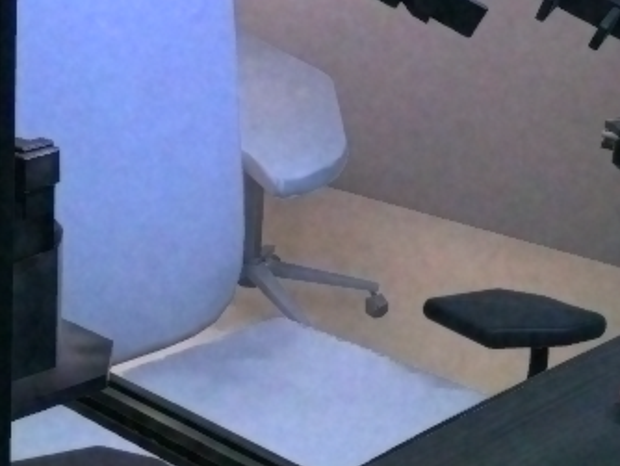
Can you tell how far the spot at pixel <56, 387> is from the camera, in m? A rough figure will do. Digits only. Answer: 0.60
Is it the spot at pixel <26, 190> or the spot at pixel <4, 51> that's closer to the camera? Answer: spot at pixel <4, 51>
Depth of the spot at pixel <598, 442> from the viewer, in m? A rough figure will do. Digits only. Answer: 0.65
